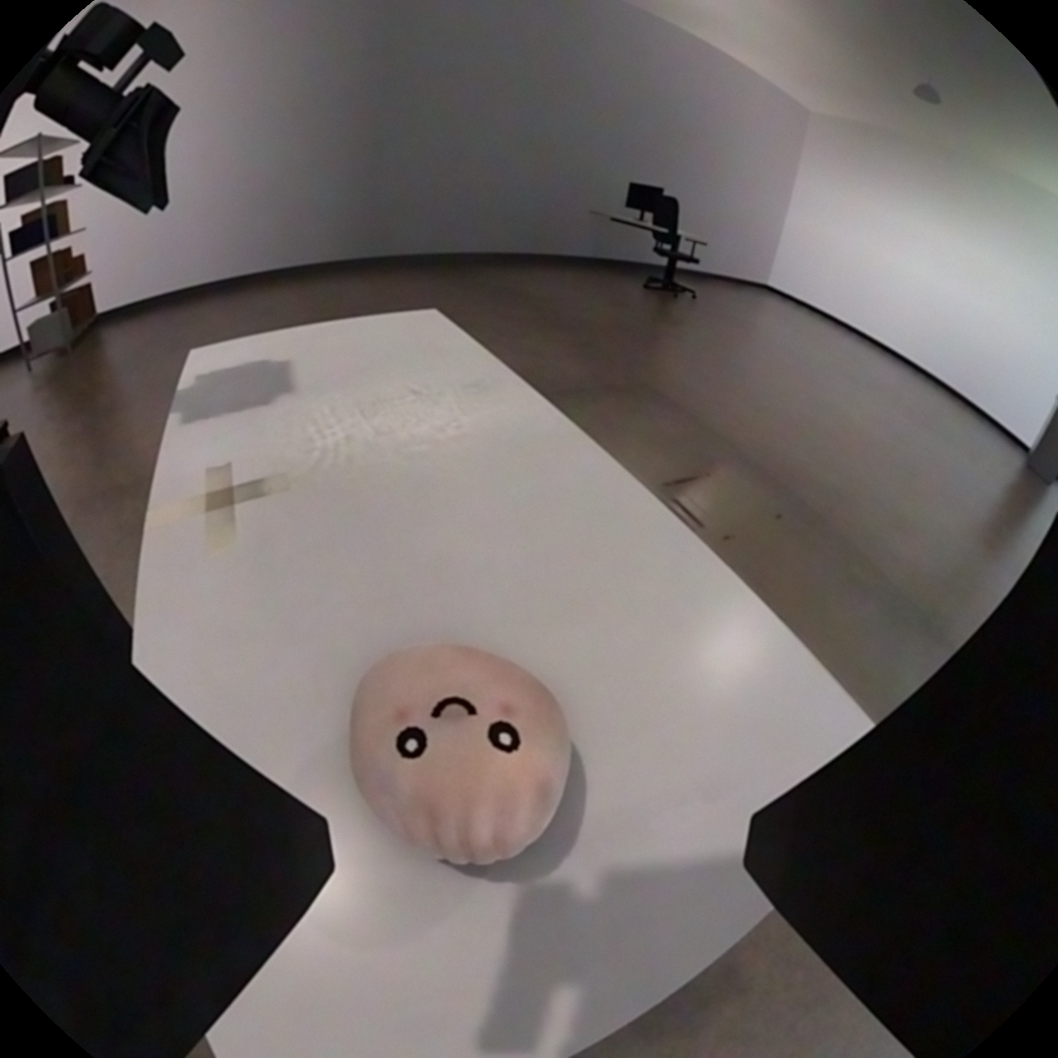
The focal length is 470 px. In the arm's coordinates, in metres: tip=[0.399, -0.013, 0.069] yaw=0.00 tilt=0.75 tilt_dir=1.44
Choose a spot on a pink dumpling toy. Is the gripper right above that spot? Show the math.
Pink dumpling toy: at (484, 743)
Where the gripper would land: (494, 899)
Error right in the picture ≈ -0.009 m
Error up in the picture ≈ 0.047 m
Picture right, in the arm's axes = (cos(yaw), sin(yaw)) = (cos(0.00), sin(0.00)) = (1.000, 0.000)
Picture up, in the arm's axes = (-sin(yaw), cos(yaw)) = (0.000, 1.000)
Move = error right * picture right + error up * picture up = -0.009 * (1.000, 0.000) + 0.047 * (0.000, 1.000) = (-0.009, 0.047) m
Goal = tip + move = (0.399, -0.013) + (-0.009, 0.047) = (0.390, 0.034) m
Distance to move = sqrt((-0.009)^2 + 0.047^2) = 0.048 m
Lined up (within 0.02 m)? 0.048 >= 0.02, so no
